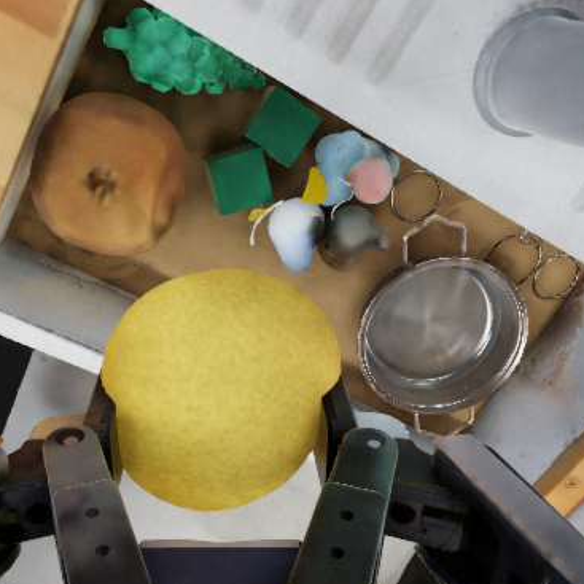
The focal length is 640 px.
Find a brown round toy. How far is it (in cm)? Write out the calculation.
Location: (129, 158)
Edge pixels: (84, 247), (133, 98)
Apparent size = √((133 − 84)² + (247 − 98)²) = 157 px
Real size ≈ 7.4 cm
Depth = focal length × real size / apparent size = 640 × 7.4 / 157 = 30.2 cm
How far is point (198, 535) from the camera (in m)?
1.140
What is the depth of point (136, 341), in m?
0.152
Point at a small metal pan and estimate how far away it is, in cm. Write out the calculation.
Location: (427, 322)
Edge pixels: (377, 392), (496, 267)
Apparent size = √((496 − 377)² + (392 − 267)²) = 173 px
Real size ≈ 9.9 cm
Depth = focal length × real size / apparent size = 640 × 9.9 / 173 = 36.6 cm
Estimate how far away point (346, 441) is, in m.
0.136
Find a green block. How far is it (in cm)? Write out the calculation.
Location: (282, 129)
Edge pixels: (254, 108), (306, 143)
Apparent size = √((306 − 254)² + (143 − 108)²) = 63 px
Real size ≈ 3.3 cm
Depth = focal length × real size / apparent size = 640 × 3.3 / 63 = 33.5 cm
